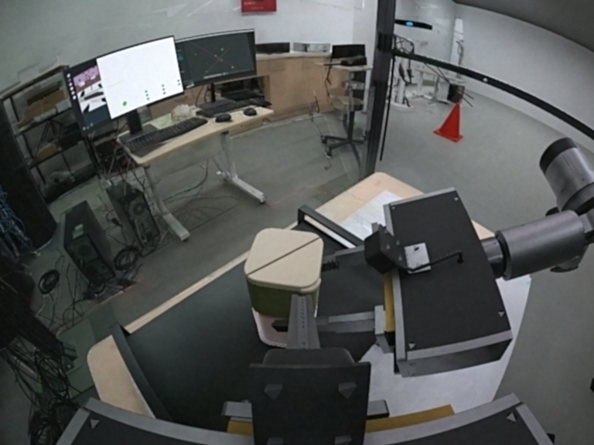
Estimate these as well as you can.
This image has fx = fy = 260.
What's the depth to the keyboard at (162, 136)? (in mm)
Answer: 1161 mm.
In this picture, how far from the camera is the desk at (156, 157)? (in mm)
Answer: 1030 mm.
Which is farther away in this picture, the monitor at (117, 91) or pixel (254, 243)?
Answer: The monitor at (117, 91).
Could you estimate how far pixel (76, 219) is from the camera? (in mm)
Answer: 1143 mm.
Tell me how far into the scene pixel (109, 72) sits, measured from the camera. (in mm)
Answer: 911 mm.
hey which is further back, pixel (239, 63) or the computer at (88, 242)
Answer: Pixel (239, 63).
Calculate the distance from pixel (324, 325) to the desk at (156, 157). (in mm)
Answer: 1110 mm.
